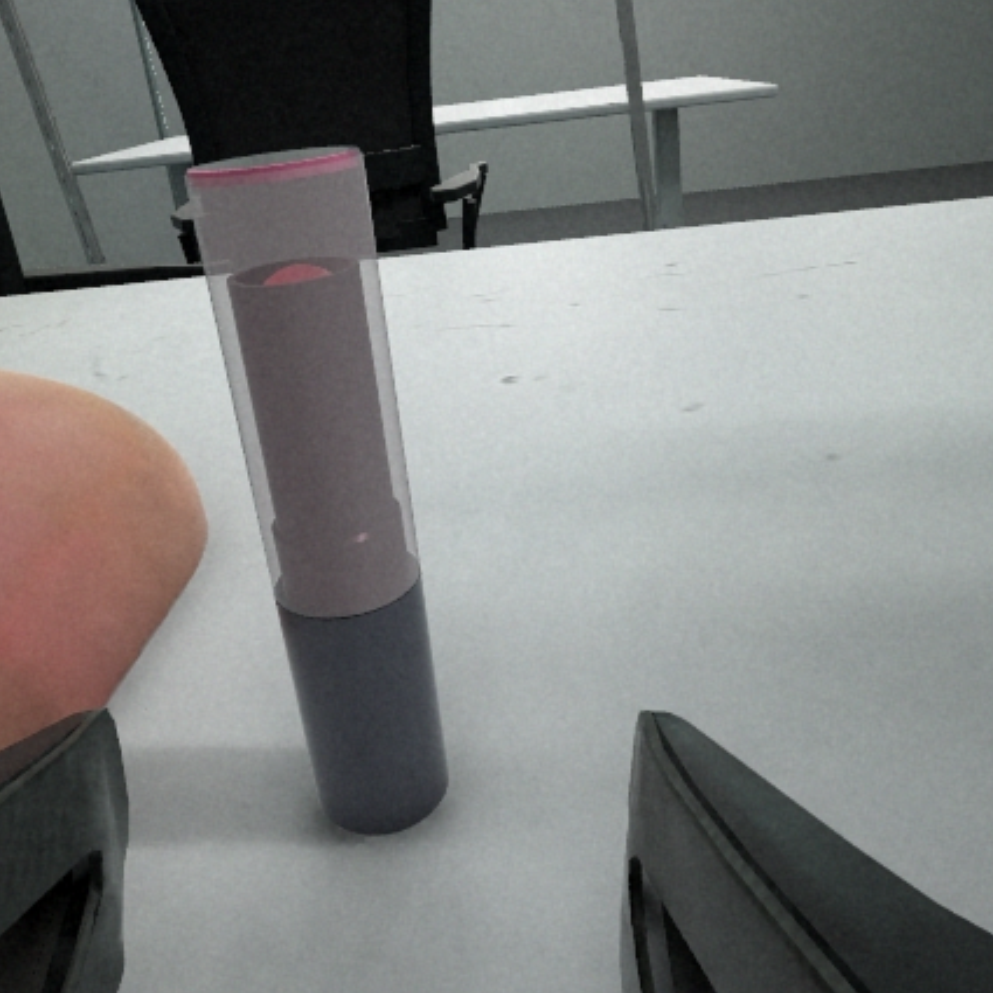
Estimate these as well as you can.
Question: What's the actual width across the cosmetic tube seen at x=318, y=309?
[A] 58 mm [B] 33 mm [C] 18 mm
Answer: C

Question: Camera-to-lipstick seen at x=358, y=657 range?
[A] 113 mm [B] 61 mm
Answer: A

